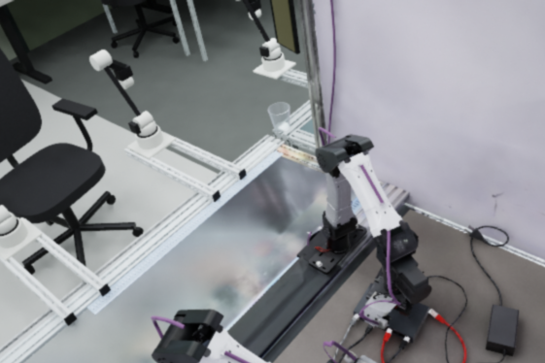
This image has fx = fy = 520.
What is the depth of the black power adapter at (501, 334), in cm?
121.7
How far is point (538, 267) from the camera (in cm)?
135.9
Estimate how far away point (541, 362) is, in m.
1.18
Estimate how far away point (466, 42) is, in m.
1.20
